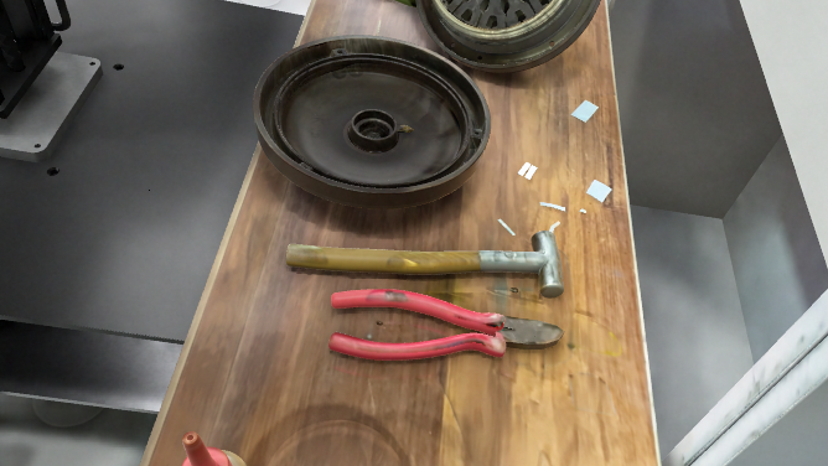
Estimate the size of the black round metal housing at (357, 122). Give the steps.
Real size ≈ 20.1 cm
Edge pixels: (255, 122), (490, 122)
Size in the image = 490 − 255 = 235 px
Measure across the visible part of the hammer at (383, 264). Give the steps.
Real size ≈ 22.3 cm
Edge pixels: (286, 264), (561, 264)
Size in the image = 561 − 286 = 275 px
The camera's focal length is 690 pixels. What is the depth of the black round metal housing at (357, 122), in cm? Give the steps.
Distance = focal length × real size / size in the image = 690 × 20.1 / 235 = 59.0 cm
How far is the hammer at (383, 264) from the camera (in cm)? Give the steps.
Distance = focal length × real size / size in the image = 690 × 22.3 / 275 = 56.0 cm
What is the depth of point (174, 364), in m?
0.827
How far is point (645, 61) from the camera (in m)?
1.062
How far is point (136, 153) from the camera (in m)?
0.793
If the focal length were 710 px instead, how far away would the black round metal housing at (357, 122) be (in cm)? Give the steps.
Distance = focal length × real size / size in the image = 710 × 20.1 / 235 = 60.7 cm
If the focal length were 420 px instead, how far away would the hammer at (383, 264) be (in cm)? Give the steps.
Distance = focal length × real size / size in the image = 420 × 22.3 / 275 = 34.1 cm
